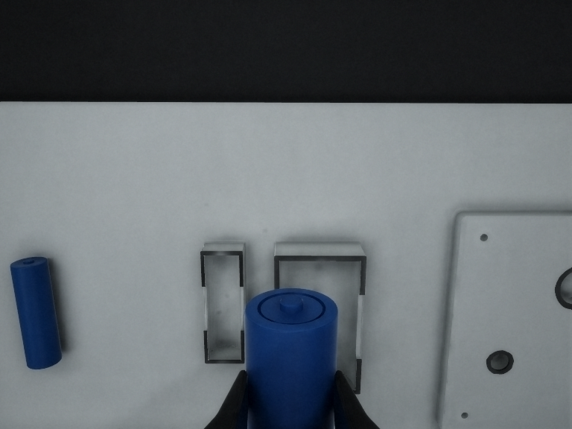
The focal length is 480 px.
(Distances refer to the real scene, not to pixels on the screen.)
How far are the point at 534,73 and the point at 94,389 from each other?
253 mm

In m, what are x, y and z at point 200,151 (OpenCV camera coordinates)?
(-0.037, -0.028, 0.211)

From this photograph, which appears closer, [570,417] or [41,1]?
[41,1]

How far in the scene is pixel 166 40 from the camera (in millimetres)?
206

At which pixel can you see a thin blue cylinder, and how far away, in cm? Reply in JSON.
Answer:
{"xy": [36, 316], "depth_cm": 21.4}

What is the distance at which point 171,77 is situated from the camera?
20.9 cm

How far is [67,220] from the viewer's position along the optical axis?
0.218 m

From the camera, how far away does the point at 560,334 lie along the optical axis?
8.82 inches

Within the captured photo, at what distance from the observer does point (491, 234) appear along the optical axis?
0.212m

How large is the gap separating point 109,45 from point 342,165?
0.113 metres

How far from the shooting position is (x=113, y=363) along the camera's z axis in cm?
23.6

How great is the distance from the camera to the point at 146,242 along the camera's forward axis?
221 mm

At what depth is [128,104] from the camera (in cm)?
20.6

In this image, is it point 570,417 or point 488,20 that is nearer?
point 488,20

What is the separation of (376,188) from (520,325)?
0.093 metres

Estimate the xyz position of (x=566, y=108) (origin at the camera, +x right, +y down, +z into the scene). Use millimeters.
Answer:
(121, -46, 207)

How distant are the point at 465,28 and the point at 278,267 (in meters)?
0.129
